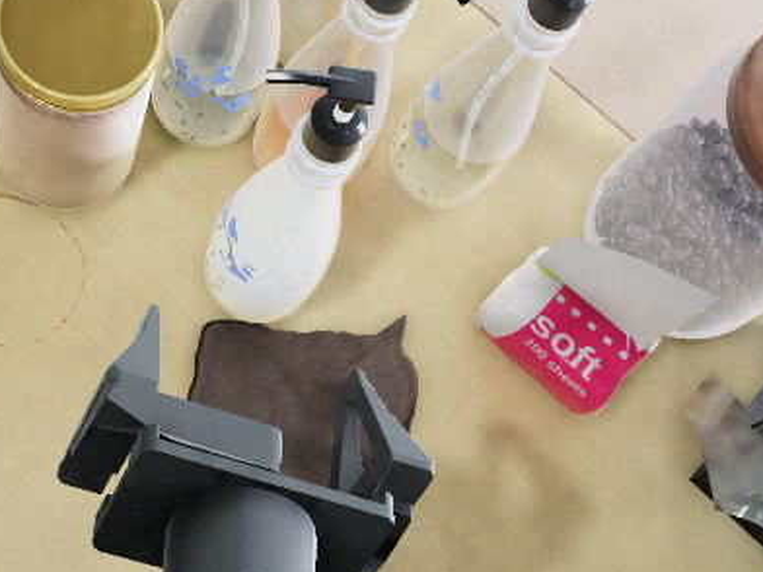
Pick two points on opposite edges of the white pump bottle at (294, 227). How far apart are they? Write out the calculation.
Real size ≈ 6.5 cm
Endpoints: (231, 196), (334, 247)
Apparent size = √((334 − 231)² + (247 − 196)²) = 115 px
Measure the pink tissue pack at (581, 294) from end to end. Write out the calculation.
Real size ≈ 9.4 cm
Endpoints: (539, 249), (642, 359)
Apparent size = √((642 − 539)² + (359 − 249)²) = 151 px
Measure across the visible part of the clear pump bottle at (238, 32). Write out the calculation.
Real size ≈ 6.3 cm
Endpoints: (174, 13), (279, 45)
Apparent size = √((279 − 174)² + (45 − 13)²) = 110 px
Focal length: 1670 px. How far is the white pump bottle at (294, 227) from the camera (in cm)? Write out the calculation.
Distance = focal length × real size ÷ apparent size = 1670 × 6.5 ÷ 115 = 94.4 cm
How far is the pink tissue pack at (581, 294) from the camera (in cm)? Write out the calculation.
Distance = focal length × real size ÷ apparent size = 1670 × 9.4 ÷ 151 = 104.0 cm
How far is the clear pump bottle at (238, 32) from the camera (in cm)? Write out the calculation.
Distance = focal length × real size ÷ apparent size = 1670 × 6.3 ÷ 110 = 95.6 cm
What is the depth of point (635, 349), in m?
1.041
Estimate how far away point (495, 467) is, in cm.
104.6
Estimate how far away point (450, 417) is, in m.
1.049
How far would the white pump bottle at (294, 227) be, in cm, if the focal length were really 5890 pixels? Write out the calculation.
Distance = focal length × real size ÷ apparent size = 5890 × 6.5 ÷ 115 = 332.9 cm
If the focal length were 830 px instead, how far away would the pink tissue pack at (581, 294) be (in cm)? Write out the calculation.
Distance = focal length × real size ÷ apparent size = 830 × 9.4 ÷ 151 = 51.7 cm
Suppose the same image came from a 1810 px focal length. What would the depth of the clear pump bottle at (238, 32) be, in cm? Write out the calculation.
Distance = focal length × real size ÷ apparent size = 1810 × 6.3 ÷ 110 = 103.7 cm
